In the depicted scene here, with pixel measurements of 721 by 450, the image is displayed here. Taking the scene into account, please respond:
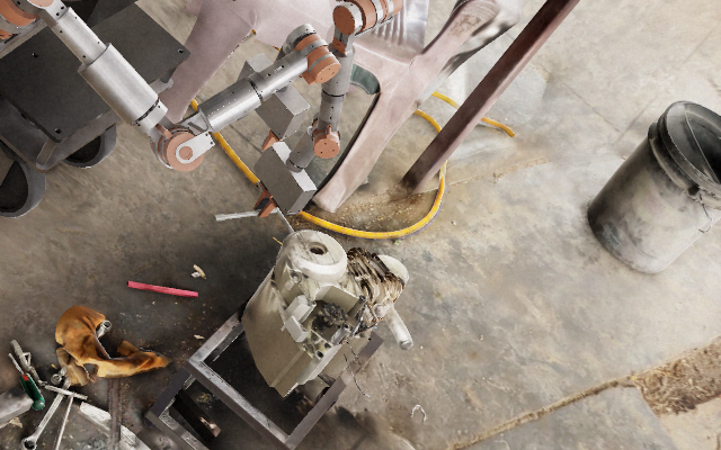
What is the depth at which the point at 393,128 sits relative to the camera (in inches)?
148.10

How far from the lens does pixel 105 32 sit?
3.325m

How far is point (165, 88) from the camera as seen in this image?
344.9 cm

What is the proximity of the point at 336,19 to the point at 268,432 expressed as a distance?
2.788ft

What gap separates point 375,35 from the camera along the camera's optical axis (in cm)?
365.4

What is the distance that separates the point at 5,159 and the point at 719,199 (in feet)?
6.224

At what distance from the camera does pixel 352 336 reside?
308.3cm

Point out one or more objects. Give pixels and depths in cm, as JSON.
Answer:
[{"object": "yellow hose", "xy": [317, 219], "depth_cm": 386.0}, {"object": "motorcycle engine", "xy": [313, 326], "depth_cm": 307.4}, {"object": "black metal engine stand", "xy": [225, 393], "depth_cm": 305.2}, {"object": "orange rag", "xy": [82, 362], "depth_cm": 323.3}, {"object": "grey bucket", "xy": [679, 161], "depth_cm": 416.6}]

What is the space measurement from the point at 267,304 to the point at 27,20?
73.9 centimetres

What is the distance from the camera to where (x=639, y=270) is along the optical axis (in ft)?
14.442

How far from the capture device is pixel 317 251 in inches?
123.65

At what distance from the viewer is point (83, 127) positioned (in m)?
3.249

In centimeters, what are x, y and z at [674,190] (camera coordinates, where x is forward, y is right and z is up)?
(420.7, 81.5, 8.9)

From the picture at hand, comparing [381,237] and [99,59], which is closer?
[99,59]

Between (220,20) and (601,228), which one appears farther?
(601,228)

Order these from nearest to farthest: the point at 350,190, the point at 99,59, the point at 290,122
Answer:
1. the point at 99,59
2. the point at 290,122
3. the point at 350,190

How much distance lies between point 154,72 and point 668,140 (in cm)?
149.2

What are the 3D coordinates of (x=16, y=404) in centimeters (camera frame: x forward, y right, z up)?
(307.2, -65.3, -34.1)
